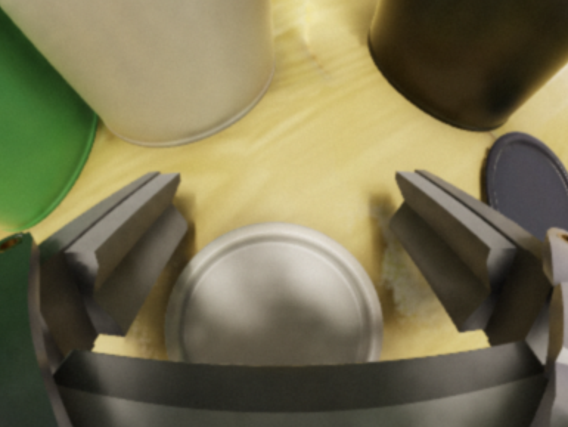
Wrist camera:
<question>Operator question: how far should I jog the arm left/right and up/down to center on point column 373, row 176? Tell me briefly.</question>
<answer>Correction is 39 mm to the right and 1 mm up.</answer>
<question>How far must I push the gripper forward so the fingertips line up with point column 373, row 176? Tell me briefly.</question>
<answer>Roughly 21 mm.</answer>
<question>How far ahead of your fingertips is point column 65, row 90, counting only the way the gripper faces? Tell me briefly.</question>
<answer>Approx. 19 mm.</answer>
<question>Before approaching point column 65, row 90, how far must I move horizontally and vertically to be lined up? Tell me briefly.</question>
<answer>The move is 103 mm to the left and 48 mm up.</answer>
